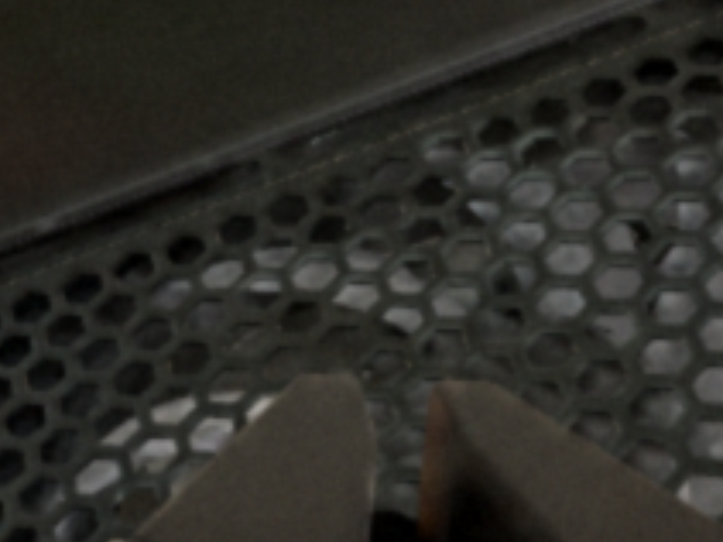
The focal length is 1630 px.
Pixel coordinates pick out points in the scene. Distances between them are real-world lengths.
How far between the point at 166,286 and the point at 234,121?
24 millimetres

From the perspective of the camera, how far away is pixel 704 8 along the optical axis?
212mm

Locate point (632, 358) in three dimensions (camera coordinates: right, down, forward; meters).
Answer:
(0.028, 0.009, 0.173)

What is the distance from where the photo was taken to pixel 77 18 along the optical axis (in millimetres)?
239

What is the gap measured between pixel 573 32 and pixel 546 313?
0.045 metres

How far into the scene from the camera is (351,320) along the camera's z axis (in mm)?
185

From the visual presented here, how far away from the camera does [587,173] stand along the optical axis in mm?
217

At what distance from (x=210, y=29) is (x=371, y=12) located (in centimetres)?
2.3

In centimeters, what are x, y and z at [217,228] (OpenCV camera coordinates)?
(-1.8, -0.5, 20.1)

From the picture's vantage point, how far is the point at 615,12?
0.700 feet

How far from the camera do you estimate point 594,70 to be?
8.07 inches

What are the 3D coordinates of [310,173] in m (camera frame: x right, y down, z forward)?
(-0.006, -0.012, 0.204)

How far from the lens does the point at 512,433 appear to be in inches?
3.78

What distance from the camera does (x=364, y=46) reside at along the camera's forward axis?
0.718 feet

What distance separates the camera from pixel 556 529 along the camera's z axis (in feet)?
0.263
